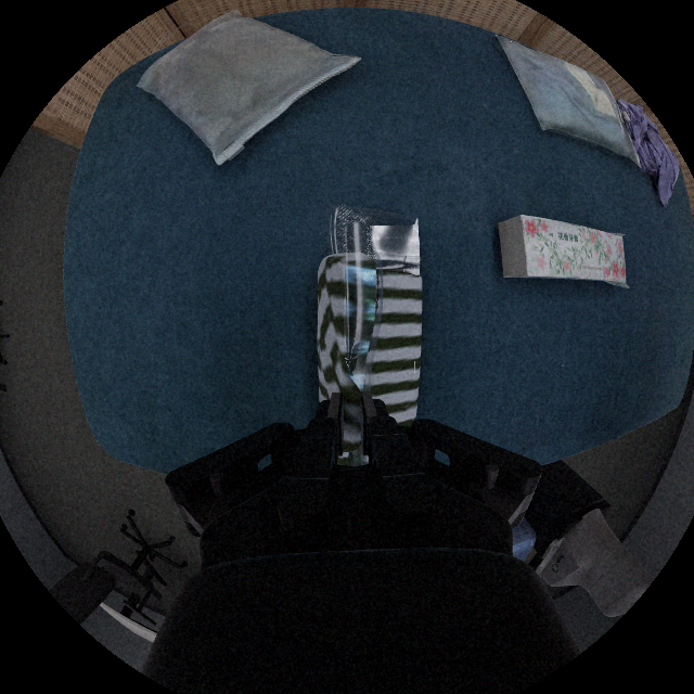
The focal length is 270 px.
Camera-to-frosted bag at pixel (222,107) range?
Depth: 172 mm.

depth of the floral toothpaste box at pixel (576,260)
Estimated at 192 mm.

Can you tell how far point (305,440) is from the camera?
About 89 mm.

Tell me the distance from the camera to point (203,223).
Close to 226 mm.

